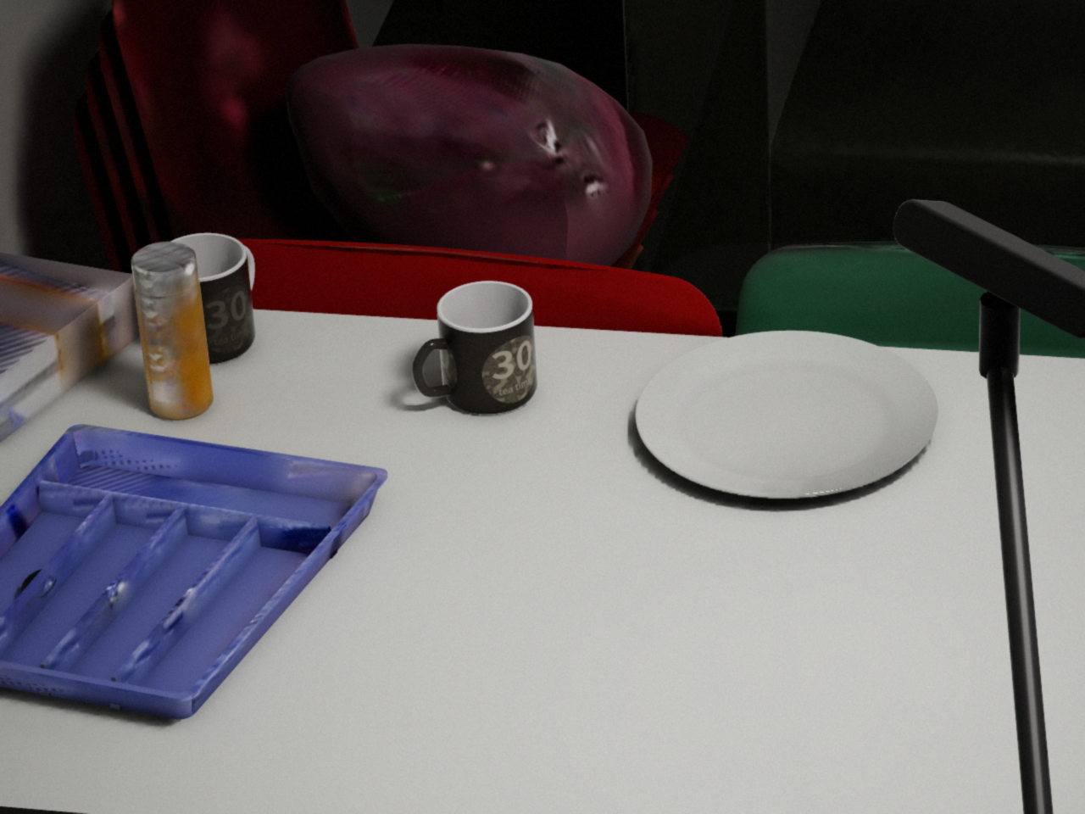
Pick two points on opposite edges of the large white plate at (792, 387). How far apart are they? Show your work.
Physical size: about 26.3 cm
Opposite edges: (635, 414), (938, 414)
Apparent size = 938 - 635 = 303 px
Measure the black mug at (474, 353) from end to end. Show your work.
Physical size: about 11.9 cm
Opposite edges: (474, 282), (474, 413)
Apparent size = 413 - 282 = 131 px
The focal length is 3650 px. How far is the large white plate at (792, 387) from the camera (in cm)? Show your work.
Distance = focal length * physical size / apparent size = 3650 * 26.3 / 303 = 316.8 cm
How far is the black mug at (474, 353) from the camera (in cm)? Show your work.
Distance = focal length * physical size / apparent size = 3650 * 11.9 / 131 = 331.6 cm
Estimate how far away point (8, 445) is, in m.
3.236
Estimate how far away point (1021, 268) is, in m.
2.128
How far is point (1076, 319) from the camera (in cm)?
209.5
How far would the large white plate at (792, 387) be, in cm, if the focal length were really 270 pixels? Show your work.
Distance = focal length * physical size / apparent size = 270 * 26.3 / 303 = 23.4 cm
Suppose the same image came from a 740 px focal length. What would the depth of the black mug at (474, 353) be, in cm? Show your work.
Distance = focal length * physical size / apparent size = 740 * 11.9 / 131 = 67.2 cm
